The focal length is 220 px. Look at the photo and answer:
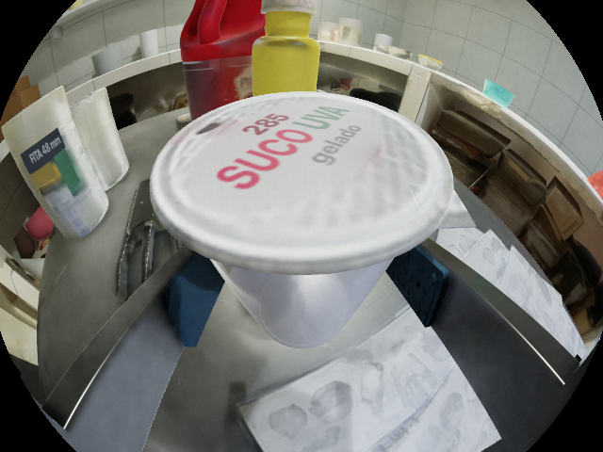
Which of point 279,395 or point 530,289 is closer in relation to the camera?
point 279,395

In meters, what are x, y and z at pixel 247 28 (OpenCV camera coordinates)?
(-0.056, -0.203, 0.157)

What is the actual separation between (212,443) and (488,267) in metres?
0.328

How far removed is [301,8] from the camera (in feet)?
0.322

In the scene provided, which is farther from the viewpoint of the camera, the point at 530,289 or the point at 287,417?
the point at 530,289

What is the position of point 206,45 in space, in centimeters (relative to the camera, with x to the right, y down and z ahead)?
(-9.4, -17.9, 15.2)

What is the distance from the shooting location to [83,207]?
0.574 ft

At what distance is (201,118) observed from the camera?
2.36 inches

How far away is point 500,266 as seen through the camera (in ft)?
0.659

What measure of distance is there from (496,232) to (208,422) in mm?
420

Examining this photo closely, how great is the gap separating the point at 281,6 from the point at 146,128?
46.0cm

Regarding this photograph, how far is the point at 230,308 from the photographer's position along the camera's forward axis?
0.542ft

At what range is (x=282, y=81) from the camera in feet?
0.447

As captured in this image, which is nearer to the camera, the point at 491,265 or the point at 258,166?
the point at 258,166

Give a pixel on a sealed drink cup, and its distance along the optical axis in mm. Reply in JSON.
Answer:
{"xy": [317, 250], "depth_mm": 28}

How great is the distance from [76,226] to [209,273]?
27.5cm

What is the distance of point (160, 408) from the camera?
0.329ft

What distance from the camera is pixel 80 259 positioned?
16.8 centimetres
